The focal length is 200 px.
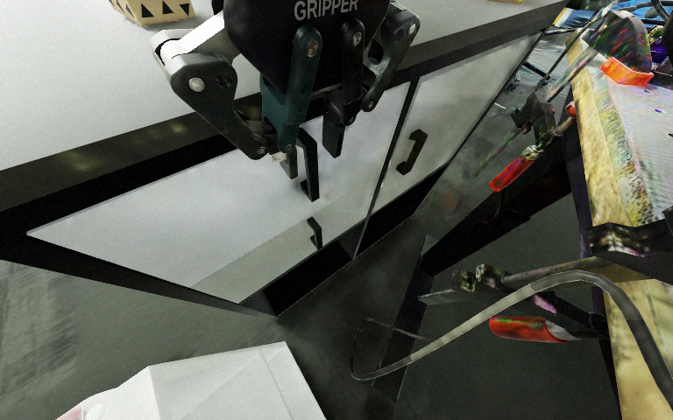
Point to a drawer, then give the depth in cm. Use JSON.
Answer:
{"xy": [278, 254], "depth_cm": 34.3}

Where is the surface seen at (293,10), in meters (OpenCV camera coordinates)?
(-0.017, -0.077, 0.075)

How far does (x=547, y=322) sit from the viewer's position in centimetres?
17.6

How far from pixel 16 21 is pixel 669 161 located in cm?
56.8

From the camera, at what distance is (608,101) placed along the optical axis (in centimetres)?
18.2

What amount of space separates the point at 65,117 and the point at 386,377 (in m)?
0.799

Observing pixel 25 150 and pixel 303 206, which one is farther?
pixel 303 206

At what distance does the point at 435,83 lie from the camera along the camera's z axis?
263 millimetres

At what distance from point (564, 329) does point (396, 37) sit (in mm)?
261

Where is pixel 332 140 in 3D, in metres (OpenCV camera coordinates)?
(-0.004, -0.062, 0.173)

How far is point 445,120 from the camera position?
376 millimetres

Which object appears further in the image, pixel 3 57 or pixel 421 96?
pixel 421 96

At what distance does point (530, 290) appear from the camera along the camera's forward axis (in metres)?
0.104

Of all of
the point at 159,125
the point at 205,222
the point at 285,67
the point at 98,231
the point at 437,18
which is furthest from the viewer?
the point at 437,18

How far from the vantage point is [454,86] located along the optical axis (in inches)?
11.84

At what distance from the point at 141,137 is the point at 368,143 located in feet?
0.752

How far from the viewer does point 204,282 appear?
26.5 centimetres

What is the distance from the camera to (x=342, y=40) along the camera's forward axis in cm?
9.3
